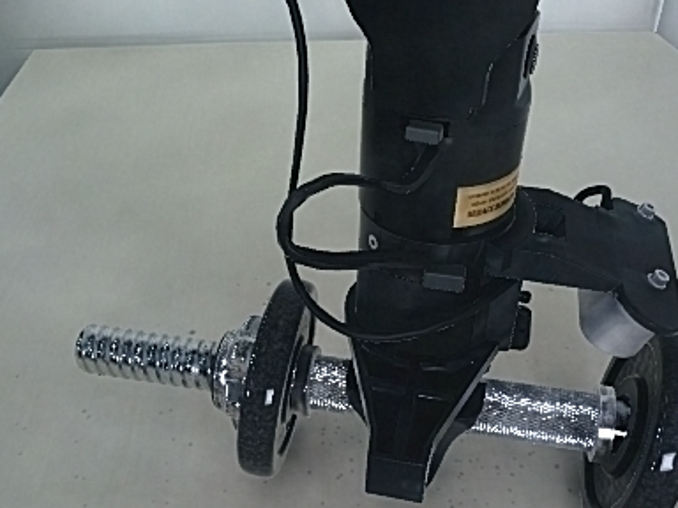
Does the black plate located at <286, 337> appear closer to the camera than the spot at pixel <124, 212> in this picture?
yes
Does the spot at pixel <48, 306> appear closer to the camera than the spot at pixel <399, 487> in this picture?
no
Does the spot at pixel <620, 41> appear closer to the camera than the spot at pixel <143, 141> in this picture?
no
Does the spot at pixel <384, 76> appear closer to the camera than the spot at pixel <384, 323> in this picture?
yes
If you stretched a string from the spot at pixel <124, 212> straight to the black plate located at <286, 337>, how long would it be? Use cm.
30.0 cm
